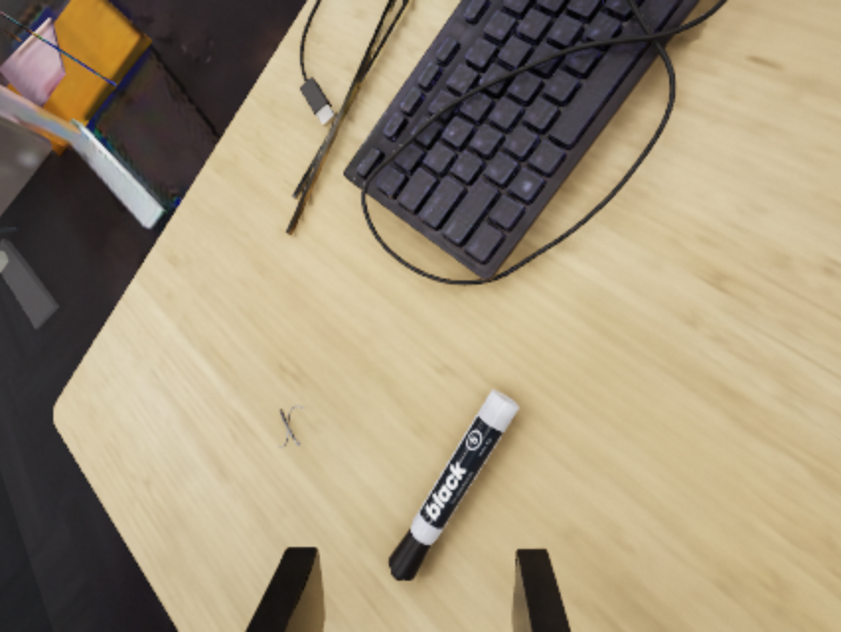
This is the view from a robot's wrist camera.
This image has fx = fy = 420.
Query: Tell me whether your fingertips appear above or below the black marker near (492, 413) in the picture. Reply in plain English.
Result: In the picture, the fingertips are below the black marker near (492, 413).
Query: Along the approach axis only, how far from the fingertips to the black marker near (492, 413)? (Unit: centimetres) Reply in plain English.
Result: To be level with the black marker near (492, 413), the gripper must still advance 13.1 centimetres.
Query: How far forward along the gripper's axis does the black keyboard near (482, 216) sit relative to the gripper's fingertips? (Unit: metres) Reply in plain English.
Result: Depth-wise, along the approach, the black keyboard near (482, 216) lies in front of the fingers by 0.175 metres.
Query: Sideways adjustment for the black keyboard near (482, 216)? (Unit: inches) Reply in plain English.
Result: Centering the tool tip on the black keyboard near (482, 216) calls for a sideways translation of 1.0 inches right.
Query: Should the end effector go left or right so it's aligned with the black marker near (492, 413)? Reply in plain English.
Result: Aligning the TCP with the black marker near (492, 413) requires a shift to the right.
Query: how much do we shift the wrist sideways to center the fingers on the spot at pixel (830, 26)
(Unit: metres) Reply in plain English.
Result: The side offset from the fingertips to the spot at pixel (830, 26) works out to 0.205 metres right.
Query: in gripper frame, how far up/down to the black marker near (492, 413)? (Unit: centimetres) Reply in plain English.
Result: The gripper's vertical error to the black marker near (492, 413), expressed in its own frame, is 2.3 centimetres down.
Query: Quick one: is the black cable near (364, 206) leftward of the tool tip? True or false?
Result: True.
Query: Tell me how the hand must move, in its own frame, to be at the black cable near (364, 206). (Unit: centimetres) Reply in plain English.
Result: Measured from the fingertips in the end effector's frame, the black cable near (364, 206) lies 4.5 centimetres left, 8.8 centimetres up and 18.2 centimetres forward.
